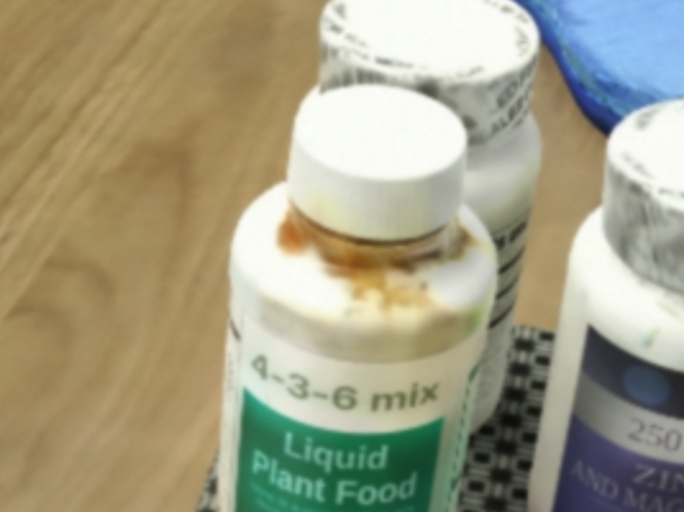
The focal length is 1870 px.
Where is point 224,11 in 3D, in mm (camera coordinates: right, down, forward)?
(-40, -82, 634)

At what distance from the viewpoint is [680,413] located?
1.018 feet

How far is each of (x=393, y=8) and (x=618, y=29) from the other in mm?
267

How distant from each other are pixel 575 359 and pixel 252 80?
0.29 metres

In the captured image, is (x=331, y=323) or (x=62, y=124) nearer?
(x=331, y=323)

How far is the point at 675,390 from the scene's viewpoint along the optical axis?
308 millimetres

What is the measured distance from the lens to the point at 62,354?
18.88 inches

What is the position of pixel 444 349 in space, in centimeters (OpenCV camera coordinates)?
(1.6, 1.4, 28.6)

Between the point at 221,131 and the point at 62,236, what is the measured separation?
0.07 meters

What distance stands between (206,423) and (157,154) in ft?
0.40

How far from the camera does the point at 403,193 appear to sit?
275 mm

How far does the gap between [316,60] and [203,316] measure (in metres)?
0.14

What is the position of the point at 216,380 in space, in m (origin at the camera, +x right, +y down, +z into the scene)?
(-0.032, 0.032, 0.476)

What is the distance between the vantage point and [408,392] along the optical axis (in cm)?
28.8

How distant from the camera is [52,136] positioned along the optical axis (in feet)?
1.85

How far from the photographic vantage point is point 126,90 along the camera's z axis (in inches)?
23.12

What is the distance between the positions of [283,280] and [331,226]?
0.46 inches

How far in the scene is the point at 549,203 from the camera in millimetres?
553

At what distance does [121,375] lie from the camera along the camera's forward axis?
475mm
